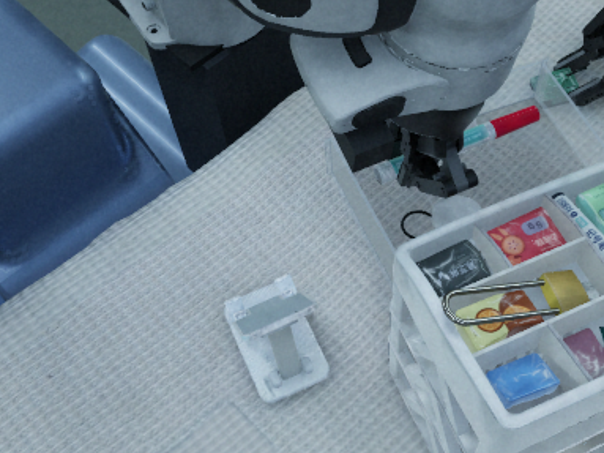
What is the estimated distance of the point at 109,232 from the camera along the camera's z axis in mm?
831

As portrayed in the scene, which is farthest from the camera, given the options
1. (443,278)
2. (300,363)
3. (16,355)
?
(16,355)

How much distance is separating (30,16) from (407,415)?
629mm

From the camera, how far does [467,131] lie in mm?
645

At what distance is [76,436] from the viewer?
726 millimetres

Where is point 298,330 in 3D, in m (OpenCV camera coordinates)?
(-0.002, 0.096, 0.751)

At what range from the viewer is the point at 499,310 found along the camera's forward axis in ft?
1.722

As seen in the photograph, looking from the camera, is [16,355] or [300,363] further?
[16,355]

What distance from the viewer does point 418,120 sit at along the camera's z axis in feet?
1.622

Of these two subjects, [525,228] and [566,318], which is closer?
[566,318]

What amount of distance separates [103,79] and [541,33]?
77.8cm

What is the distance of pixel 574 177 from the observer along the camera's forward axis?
579mm

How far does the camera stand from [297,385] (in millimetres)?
723

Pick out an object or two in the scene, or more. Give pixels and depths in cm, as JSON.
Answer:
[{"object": "yellow brass padlock", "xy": [568, 295], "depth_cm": 53.4}, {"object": "white phone stand", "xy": [278, 351], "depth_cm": 69.5}]

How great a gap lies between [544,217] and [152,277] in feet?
1.300

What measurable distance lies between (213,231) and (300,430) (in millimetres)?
224

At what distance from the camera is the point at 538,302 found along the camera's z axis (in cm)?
55.2

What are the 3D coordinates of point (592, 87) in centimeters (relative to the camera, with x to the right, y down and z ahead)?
(31.1, -14.9, 84.7)
